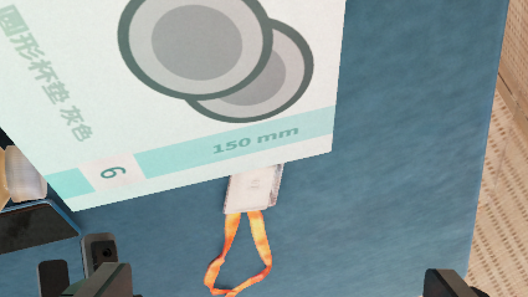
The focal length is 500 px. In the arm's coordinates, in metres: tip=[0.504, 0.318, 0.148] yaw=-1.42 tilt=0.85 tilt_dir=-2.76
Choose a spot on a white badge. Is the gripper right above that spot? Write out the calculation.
White badge: at (249, 193)
Going straight down, the gripper lands at: (209, 28)
Error right in the image ≈ 0.026 m
Error up in the image ≈ -0.307 m
Image right, in the arm's axes = (cos(yaw), sin(yaw)) = (cos(-1.42), sin(-1.42)) = (0.150, -0.989)
Image up, in the arm's axes = (-sin(yaw), cos(yaw)) = (0.989, 0.150)
Move = error right × image right + error up × image up = 0.026 × (0.150, -0.989) + (-0.307) × (0.989, 0.150) = (-0.300, -0.072) m
New position = tip + move = (0.504, 0.318) + (-0.300, -0.072) = (0.204, 0.246) m
Length of the move = √((-0.300)² + (-0.072)²) = 0.309 m
Lined up (within 0.02 m)? 0.309 ≥ 0.02, so no
